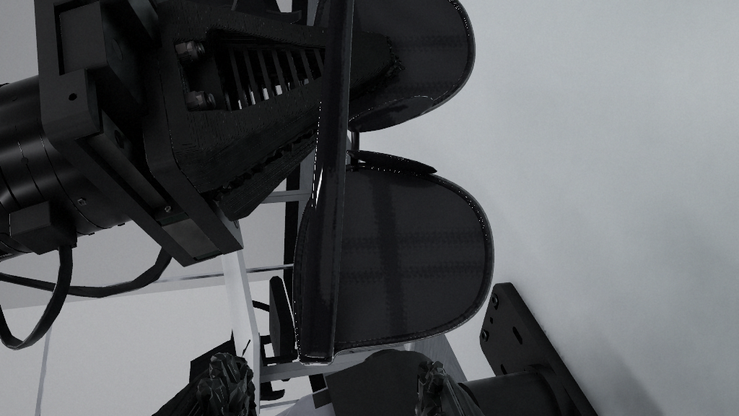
[request] i need the depth for the black sunglasses seen at (430,259)
[cm]
[reply] 19.2cm
[request] distance from camera to the spot at pixel (348,254)? [cm]
[reply] 19.6cm
[request] What's the z-distance of the spot at pixel (433,249) from the camera? [cm]
[reply] 19.4cm
[request] The spot at pixel (297,414) is how far from the camera? [cm]
[reply] 39.1cm
[request] depth of the spot at pixel (667,352)
[cm]
[reply] 34.0cm
[request] Find the real distance, not the image one, between the spot at pixel (297,414) and the black sunglasses seen at (430,259). [cm]
[reply] 23.4cm
[request] Kindly provide the distance between the spot at pixel (53,19) and the spot at pixel (525,396). [cm]
[reply] 33.9cm
[request] How much distance separates the camera from the spot at pixel (53,19)? [cm]
[reply] 19.0cm
